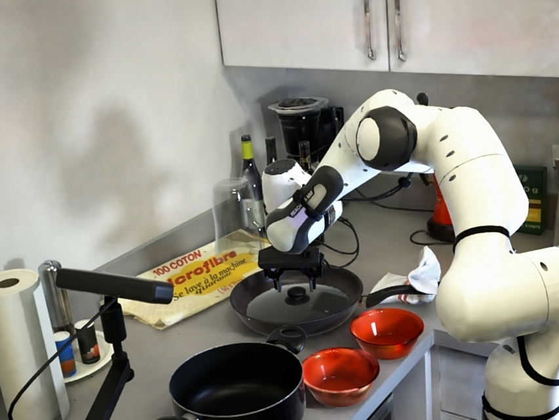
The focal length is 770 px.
the red bowl at pixel [336, 379] depth estimate: 1.5 meters
the red bowl at pixel [336, 379] to the dark frying pan at pixel [249, 289] dist: 0.4 meters
pixel [208, 230] z distance from camera: 2.3 meters
the dark frying pan at pixel [249, 289] camera depth: 1.9 meters
